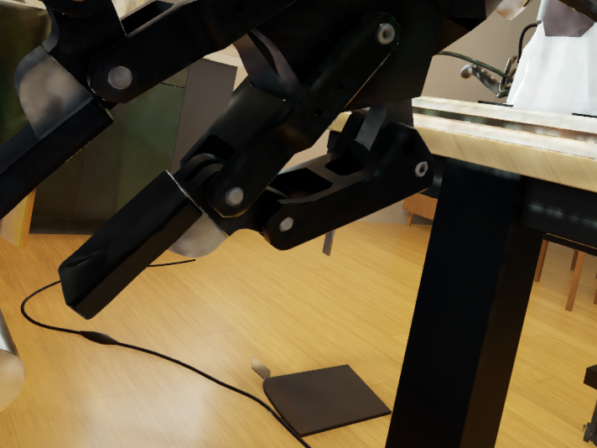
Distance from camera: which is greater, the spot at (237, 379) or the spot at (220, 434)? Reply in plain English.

That's the spot at (237, 379).

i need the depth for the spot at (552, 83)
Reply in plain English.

Its depth is about 554 millimetres.

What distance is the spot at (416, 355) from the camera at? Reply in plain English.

I'd estimate 595 millimetres.

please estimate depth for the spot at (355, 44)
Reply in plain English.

Roughly 136 millimetres.

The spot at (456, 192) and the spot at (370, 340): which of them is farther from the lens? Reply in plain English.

The spot at (370, 340) is more distant.

